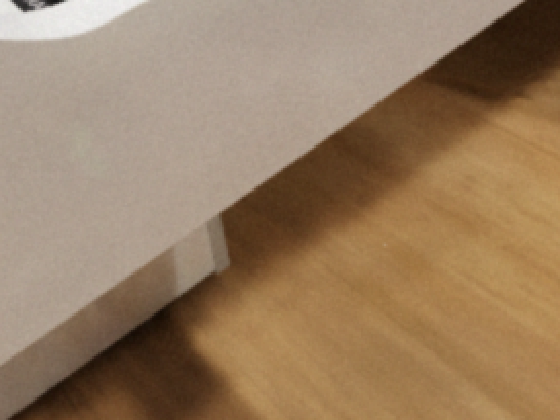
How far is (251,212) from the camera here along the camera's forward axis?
92.5cm

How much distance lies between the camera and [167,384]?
787 millimetres

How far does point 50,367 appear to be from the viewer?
0.761 metres

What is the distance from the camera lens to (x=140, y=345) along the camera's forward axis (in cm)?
81.7

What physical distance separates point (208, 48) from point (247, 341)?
2.035 feet

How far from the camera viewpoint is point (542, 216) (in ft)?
2.922

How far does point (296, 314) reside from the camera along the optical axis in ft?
2.722

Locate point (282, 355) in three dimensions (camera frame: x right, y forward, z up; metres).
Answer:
(-0.001, 0.800, -0.133)

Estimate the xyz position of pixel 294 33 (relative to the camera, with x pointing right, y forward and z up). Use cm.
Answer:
(0.4, 23.6, 5.0)

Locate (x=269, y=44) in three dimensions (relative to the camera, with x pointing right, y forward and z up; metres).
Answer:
(-0.003, 0.231, 0.046)

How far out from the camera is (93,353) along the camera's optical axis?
79.3 centimetres

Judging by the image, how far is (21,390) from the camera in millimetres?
750

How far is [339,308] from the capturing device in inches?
32.72
